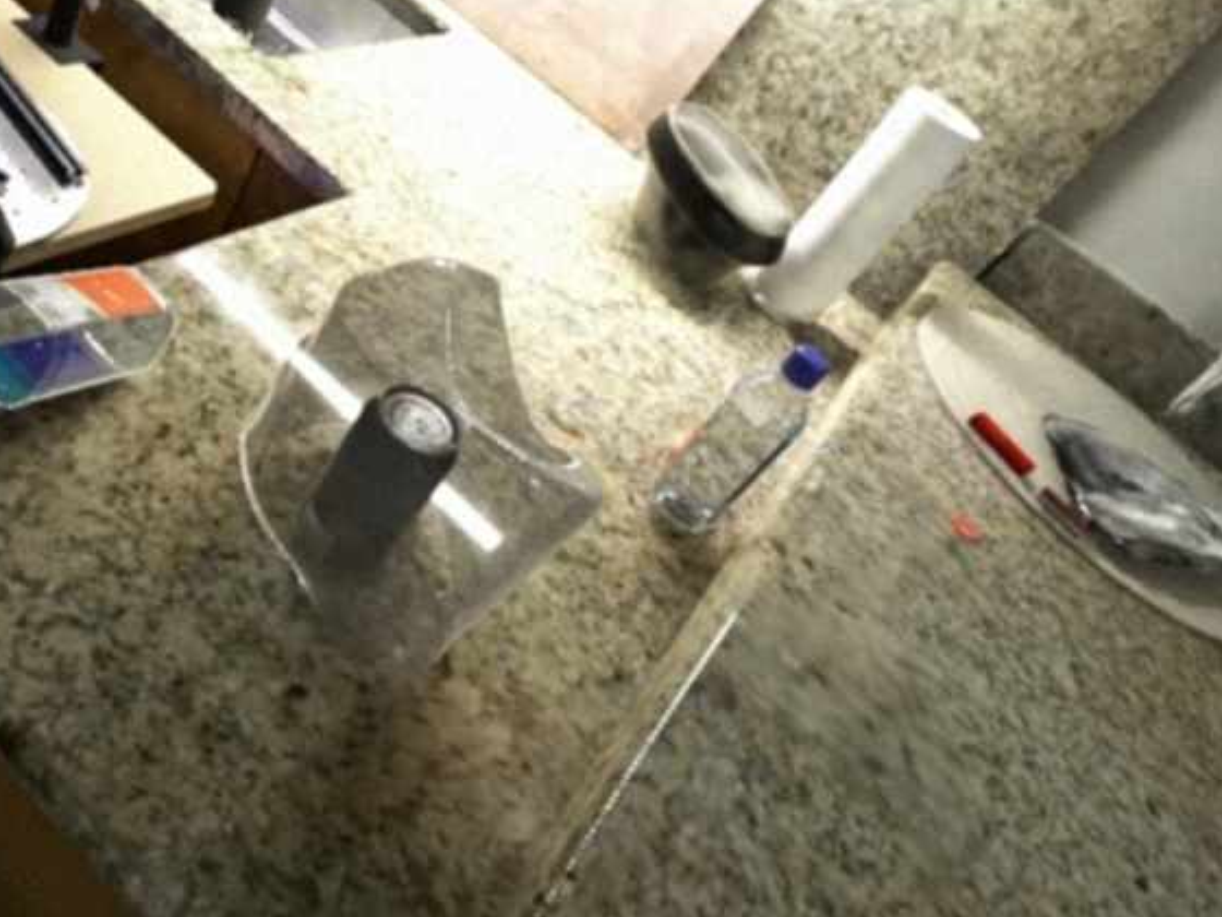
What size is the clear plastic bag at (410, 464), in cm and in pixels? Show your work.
True size ≈ 19.7 cm
Edges: (330, 306), (486, 611)
Size in pixels = sqrt((486 - 330)^2 + (611 - 306)^2) = 343 px
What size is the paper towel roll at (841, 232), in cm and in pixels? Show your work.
True size ≈ 30.1 cm
Edges: (768, 318), (950, 107)
Size in pixels = sqrt((950 - 768)^2 + (318 - 107)^2) = 279 px
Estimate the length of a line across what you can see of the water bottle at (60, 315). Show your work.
True size ≈ 6.9 cm
Edges: (49, 275), (80, 388)
Size in pixels = sqrt((80 - 49)^2 + (388 - 275)^2) = 117 px
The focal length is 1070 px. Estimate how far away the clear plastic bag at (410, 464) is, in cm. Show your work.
Depth = focal length * true size / size in pixels = 1070 * 19.7 / 343 = 61.5 cm
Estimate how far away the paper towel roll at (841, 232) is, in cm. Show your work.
Depth = focal length * true size / size in pixels = 1070 * 30.1 / 279 = 115.4 cm
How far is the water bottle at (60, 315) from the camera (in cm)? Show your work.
Depth = focal length * true size / size in pixels = 1070 * 6.9 / 117 = 63.1 cm
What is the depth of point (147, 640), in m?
0.59
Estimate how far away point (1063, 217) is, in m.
1.31
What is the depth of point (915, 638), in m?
0.73
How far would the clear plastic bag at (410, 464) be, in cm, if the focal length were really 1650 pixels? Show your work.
Depth = focal length * true size / size in pixels = 1650 * 19.7 / 343 = 94.8 cm
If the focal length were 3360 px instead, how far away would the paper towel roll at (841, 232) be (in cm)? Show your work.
Depth = focal length * true size / size in pixels = 3360 * 30.1 / 279 = 362.5 cm
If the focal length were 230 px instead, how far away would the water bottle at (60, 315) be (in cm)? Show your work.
Depth = focal length * true size / size in pixels = 230 * 6.9 / 117 = 13.6 cm
